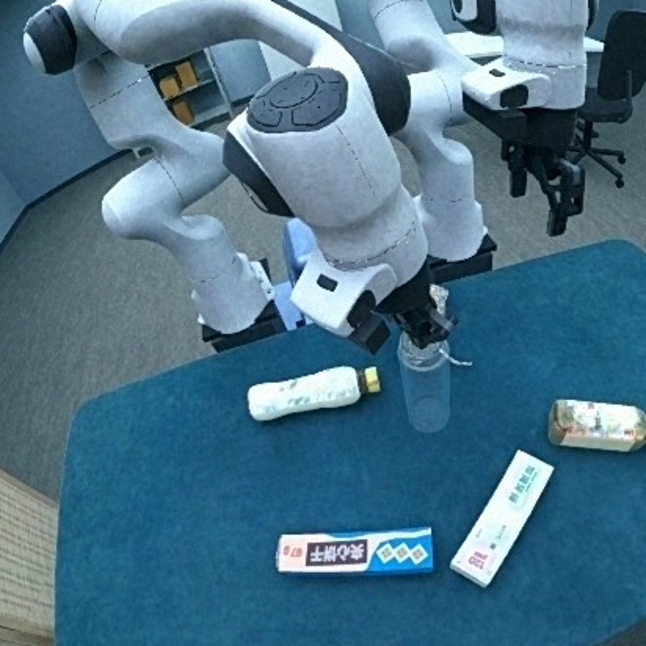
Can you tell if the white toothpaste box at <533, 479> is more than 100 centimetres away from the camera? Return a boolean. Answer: false
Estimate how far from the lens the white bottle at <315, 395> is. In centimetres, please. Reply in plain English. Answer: I'd say 67.1 centimetres.
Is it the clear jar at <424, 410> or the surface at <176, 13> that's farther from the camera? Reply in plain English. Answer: The clear jar at <424, 410> is further away.
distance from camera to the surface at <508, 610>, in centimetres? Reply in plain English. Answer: 42.2 centimetres, roughly.
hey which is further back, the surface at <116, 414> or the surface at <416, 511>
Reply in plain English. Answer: That's the surface at <116, 414>.
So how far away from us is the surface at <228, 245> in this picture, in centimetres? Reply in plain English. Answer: Approximately 79.3 centimetres.
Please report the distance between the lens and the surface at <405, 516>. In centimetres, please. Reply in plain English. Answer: Roughly 55.1 centimetres.
